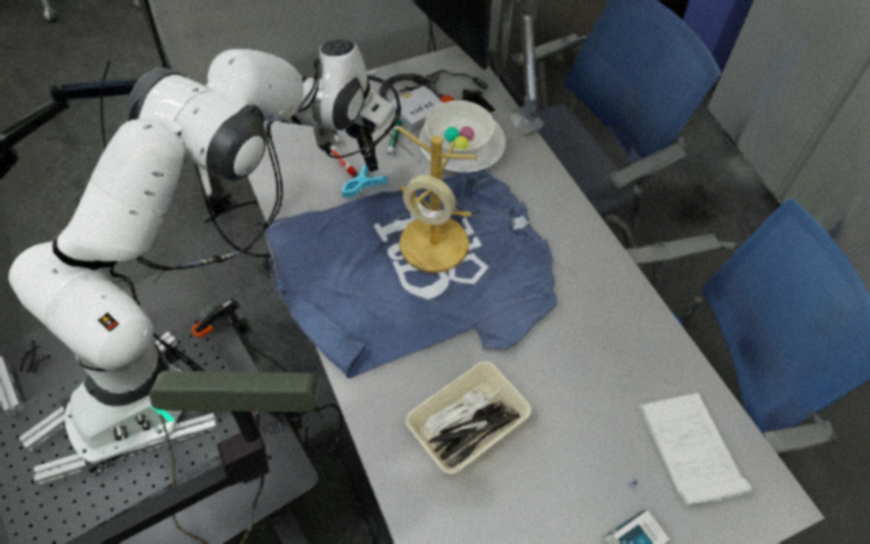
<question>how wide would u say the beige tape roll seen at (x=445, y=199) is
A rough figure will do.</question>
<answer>11 cm.</answer>
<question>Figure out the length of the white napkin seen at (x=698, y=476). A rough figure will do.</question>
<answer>22 cm.</answer>
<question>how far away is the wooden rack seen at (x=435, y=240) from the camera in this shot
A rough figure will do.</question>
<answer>163 cm.</answer>
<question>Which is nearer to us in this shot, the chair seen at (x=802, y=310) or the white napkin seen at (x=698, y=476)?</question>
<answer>The white napkin.</answer>
